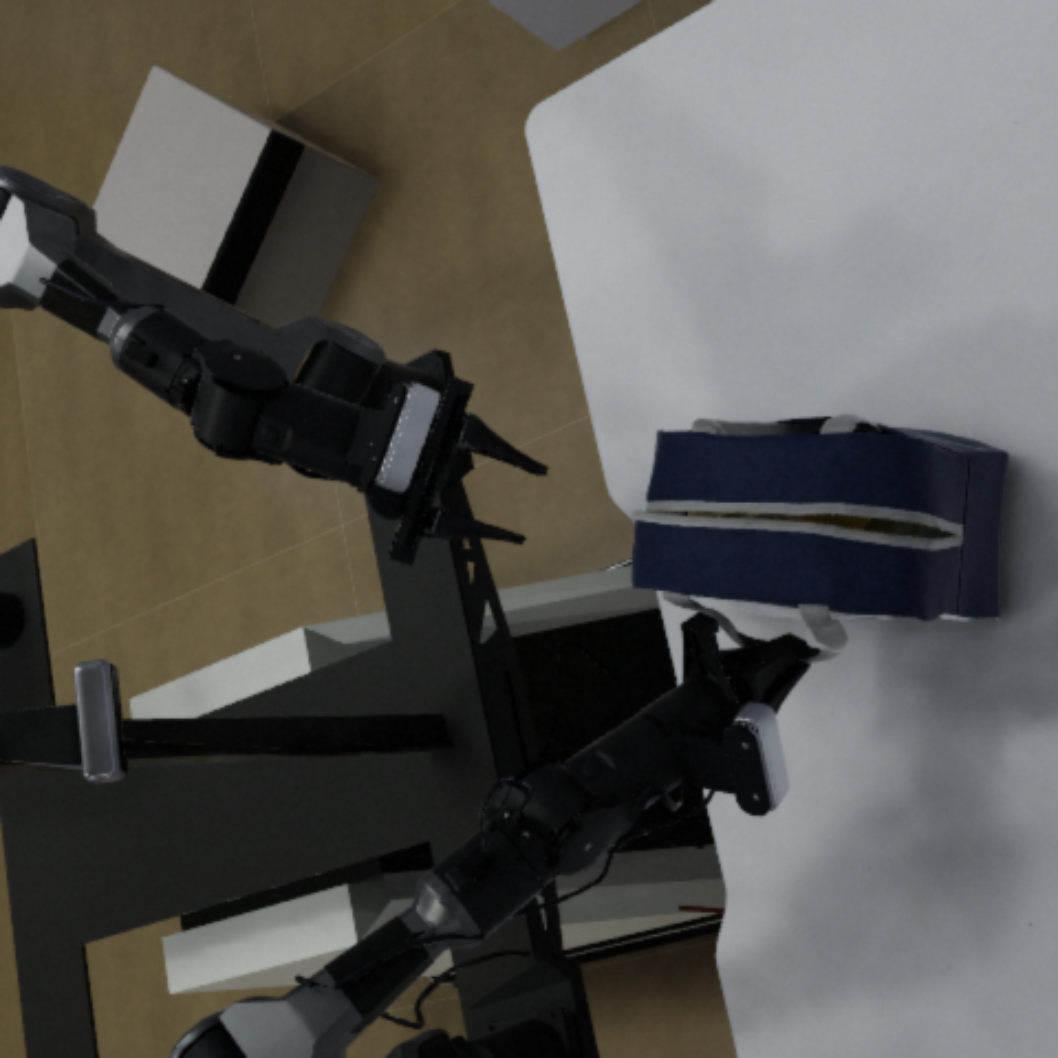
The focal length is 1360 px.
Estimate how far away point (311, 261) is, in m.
2.43
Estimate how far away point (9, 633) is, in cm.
163.1
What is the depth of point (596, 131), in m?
1.27
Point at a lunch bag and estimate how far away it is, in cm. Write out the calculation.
Location: (686, 543)
Opposite edges: (635, 527), (1000, 548)
Span in the image = sqrt((1000 - 635)^2 + (548 - 527)^2) = 366 px
Real span ≈ 26.9 cm
Depth = focal length * real span / span in the image = 1360 * 26.9 / 366 = 100.0 cm
